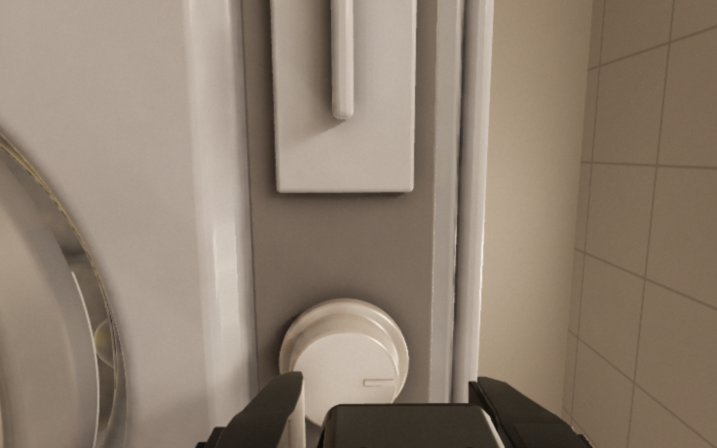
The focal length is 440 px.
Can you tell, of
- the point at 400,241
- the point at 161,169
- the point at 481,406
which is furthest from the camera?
the point at 400,241

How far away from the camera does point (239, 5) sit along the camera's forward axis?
0.505 ft

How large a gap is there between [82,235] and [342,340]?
0.315 ft

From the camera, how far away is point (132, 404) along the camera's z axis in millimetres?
160

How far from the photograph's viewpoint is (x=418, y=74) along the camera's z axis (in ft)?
0.51

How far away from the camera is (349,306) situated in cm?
16.4

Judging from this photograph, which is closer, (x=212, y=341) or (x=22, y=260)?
(x=22, y=260)

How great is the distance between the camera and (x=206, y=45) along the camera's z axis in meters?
0.14

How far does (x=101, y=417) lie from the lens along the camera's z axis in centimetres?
29.5

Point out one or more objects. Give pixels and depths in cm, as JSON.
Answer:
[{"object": "washing machine soap drawer", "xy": [332, 50], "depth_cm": 14.0}]

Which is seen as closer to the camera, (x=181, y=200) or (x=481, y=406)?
(x=481, y=406)

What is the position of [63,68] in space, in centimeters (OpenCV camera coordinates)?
(-9.4, -4.9, 13.9)

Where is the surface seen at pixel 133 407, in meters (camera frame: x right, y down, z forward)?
(-0.082, 0.067, 0.160)

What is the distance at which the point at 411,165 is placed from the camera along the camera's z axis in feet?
0.52

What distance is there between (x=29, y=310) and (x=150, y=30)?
9.4 cm

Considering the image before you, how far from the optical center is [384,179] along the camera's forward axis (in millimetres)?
158

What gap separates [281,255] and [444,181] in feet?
0.22

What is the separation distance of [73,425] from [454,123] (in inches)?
6.61
